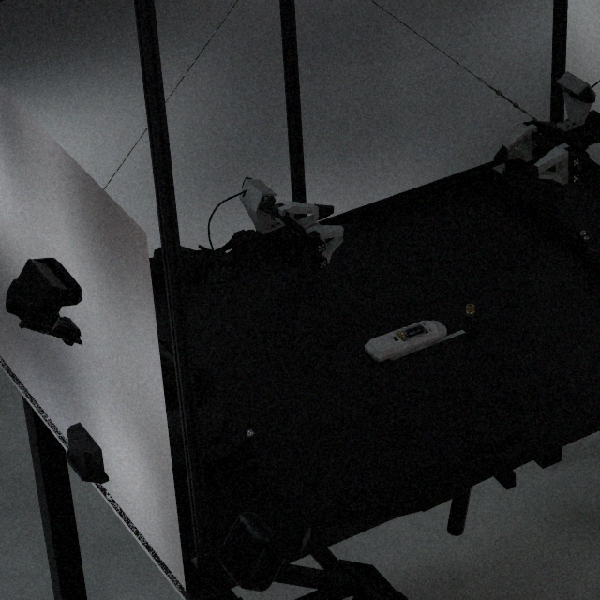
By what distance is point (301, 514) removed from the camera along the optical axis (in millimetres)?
2761

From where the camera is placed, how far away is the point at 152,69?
261.5 cm

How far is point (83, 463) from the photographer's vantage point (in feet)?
10.703

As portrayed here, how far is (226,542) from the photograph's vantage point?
2744 millimetres

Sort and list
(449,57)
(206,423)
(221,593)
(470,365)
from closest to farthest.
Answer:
(221,593)
(206,423)
(470,365)
(449,57)

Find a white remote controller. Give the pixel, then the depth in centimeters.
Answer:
(383, 342), 355.2 centimeters

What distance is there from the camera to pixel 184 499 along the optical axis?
10.721 ft

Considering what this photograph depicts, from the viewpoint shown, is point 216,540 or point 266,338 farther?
point 266,338

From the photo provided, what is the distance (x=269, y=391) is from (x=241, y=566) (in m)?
0.802

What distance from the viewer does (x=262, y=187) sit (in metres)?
3.217

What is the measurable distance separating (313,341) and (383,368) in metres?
0.147

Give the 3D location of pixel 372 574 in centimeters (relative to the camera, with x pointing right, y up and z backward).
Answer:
(10.1, -38.3, -291.1)

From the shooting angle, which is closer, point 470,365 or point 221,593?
point 221,593

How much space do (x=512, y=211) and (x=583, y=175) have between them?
475mm

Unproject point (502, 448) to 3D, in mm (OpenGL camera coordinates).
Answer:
(284, -208, -2915)

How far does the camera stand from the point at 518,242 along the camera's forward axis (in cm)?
382.4

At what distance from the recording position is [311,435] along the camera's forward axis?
3.384 m

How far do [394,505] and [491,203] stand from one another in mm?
1243
